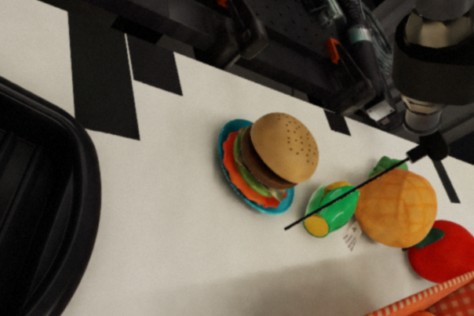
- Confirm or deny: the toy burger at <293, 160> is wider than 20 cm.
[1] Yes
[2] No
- [2]
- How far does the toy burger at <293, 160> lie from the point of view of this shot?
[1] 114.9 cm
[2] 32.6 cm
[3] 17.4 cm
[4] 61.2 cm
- [2]
